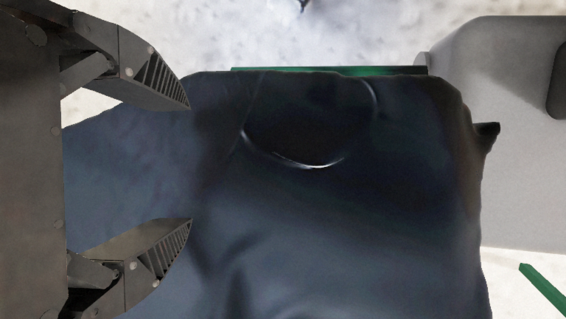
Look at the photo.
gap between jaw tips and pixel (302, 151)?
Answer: 85 millimetres
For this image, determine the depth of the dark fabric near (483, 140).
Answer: 233 millimetres
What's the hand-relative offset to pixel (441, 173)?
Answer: 173 millimetres right / 5 millimetres down / 9 millimetres forward
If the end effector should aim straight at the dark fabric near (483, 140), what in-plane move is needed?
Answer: 243 millimetres right / 19 millimetres up
